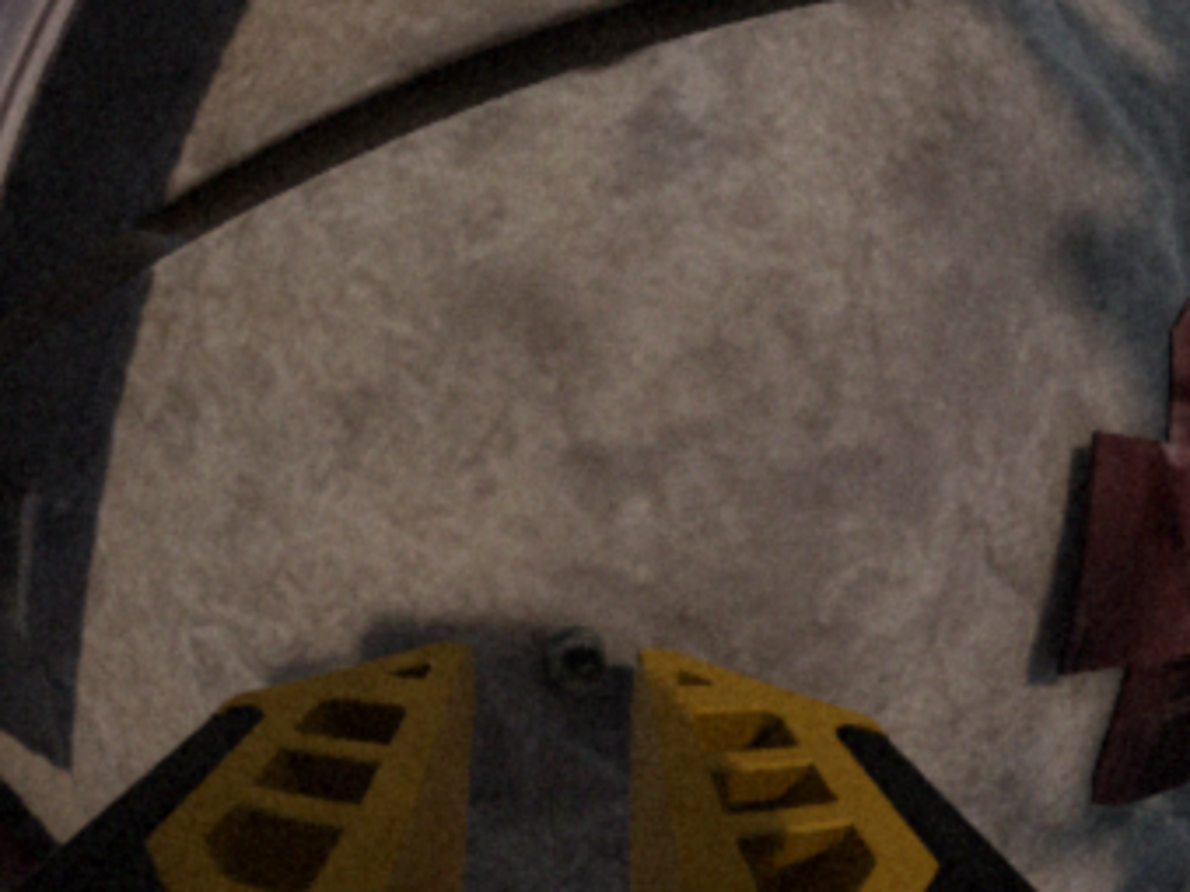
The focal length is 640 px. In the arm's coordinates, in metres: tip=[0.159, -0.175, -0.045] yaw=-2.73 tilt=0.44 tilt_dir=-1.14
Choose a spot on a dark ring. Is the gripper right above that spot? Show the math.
Dark ring: at (551, 648)
Spot straight below the gripper: (555, 649)
Offset right in the picture ≈ 0.000 m
Offset up in the picture ≈ -0.001 m
Picture right, in the arm's axes = (cos(yaw), sin(yaw)) = (cos(-2.73), sin(-2.73)) = (-0.916, -0.400)
Picture up, in the arm's axes = (-sin(yaw), cos(yaw)) = (0.400, -0.916)
Move = offset right × picture right + offset up × picture up = 0.000 × (-0.916, -0.400) + (-0.001) × (0.400, -0.916) = (0.000, 0.001) m
Goal = tip + move = (0.159, -0.175) + (0.000, 0.001) = (0.159, -0.174) m
Length of the move = √(0.000² + 0.001²) = 0.001 m
Lined up (within 0.02 m)? 0.001 < 0.02, so yes
